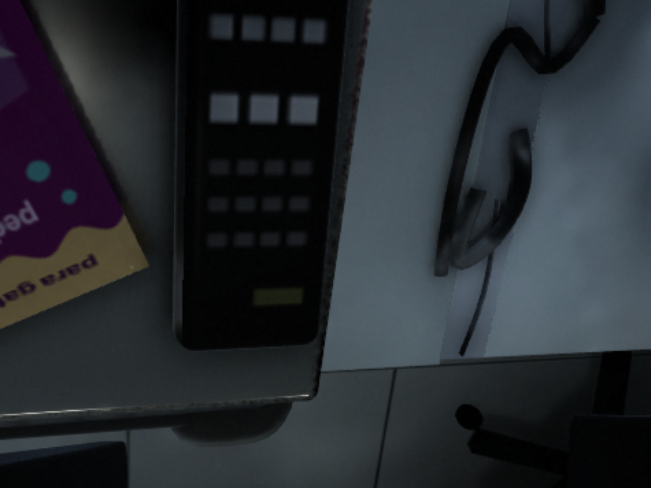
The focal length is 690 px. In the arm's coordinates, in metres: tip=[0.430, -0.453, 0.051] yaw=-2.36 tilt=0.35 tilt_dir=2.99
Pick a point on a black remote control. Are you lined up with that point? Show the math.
Black remote control: pixel (254, 226)
Going straight down, the gripper lands at: (214, 181)
Offset right in the image ≈ 0.010 m
Offset up in the image ≈ -0.014 m
Image right, in the arm's axes = (cos(yaw), sin(yaw)) = (cos(-2.36), sin(-2.36)) = (-0.710, -0.704)
Image up, in the arm's axes = (-sin(yaw), cos(yaw)) = (0.704, -0.710)
Move = offset right × image right + offset up × image up = 0.010 × (-0.710, -0.704) + (-0.014) × (0.704, -0.710) = (-0.017, 0.003) m
Target = tip + move = (0.430, -0.453) + (-0.017, 0.003) = (0.413, -0.450) m
Distance to move = √((-0.017)² + 0.003²) = 0.017 m
Lined up (within 0.02 m)? 0.017 < 0.02, so yes
